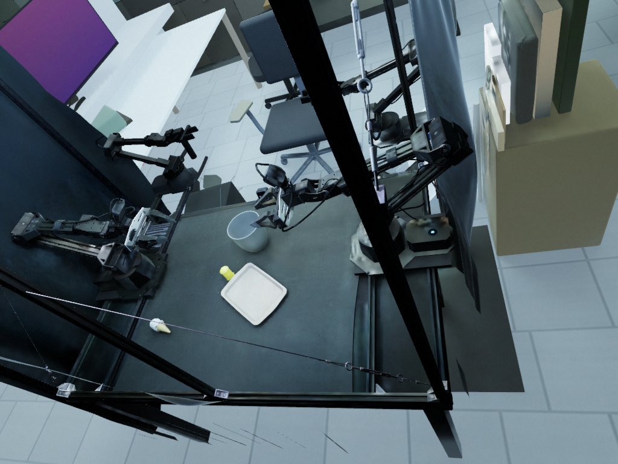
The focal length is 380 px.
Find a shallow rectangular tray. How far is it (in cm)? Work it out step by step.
Position in the image: (260, 298)
Endpoints: (238, 311), (269, 275)
Size in the image = √((269 - 238)² + (311 - 275)²) = 48 px
True size ≈ 14.9 cm
Depth = focal length × true size / size in the image = 380 × 14.9 / 48 = 118.0 cm
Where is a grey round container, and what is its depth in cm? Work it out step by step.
Position in the image: (258, 241)
Endpoints: (235, 216), (264, 246)
Size in the image = √((264 - 235)² + (246 - 216)²) = 42 px
True size ≈ 14.7 cm
Depth = focal length × true size / size in the image = 380 × 14.7 / 42 = 133.0 cm
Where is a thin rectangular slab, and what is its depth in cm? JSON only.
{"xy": [502, 115], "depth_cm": 128.3}
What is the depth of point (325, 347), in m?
1.042
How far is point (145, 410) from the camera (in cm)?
148.5
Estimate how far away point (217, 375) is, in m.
1.112
